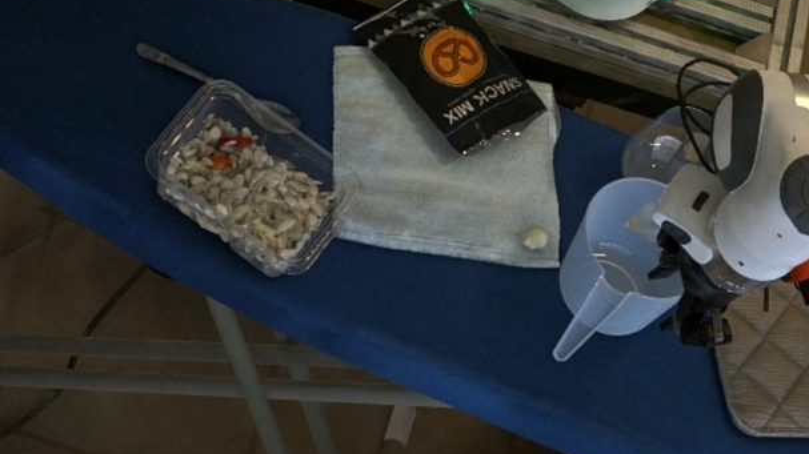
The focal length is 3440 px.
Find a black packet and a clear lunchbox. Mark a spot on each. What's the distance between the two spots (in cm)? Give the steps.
Black packet: pixel (457, 73), depth ≈ 344.4 cm
Clear lunchbox: pixel (277, 140), depth ≈ 331.2 cm
Gap in the image plane ≈ 18.3 cm
Depth gap = 344.4 − 331.2 = 13.2 cm
Straight-line distance = √(gap in the image plane² + depth gap²) = √(18.3² + 13.2²) = 22.6 cm
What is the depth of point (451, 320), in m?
3.344
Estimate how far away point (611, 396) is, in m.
3.365
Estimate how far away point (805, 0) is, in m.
3.744
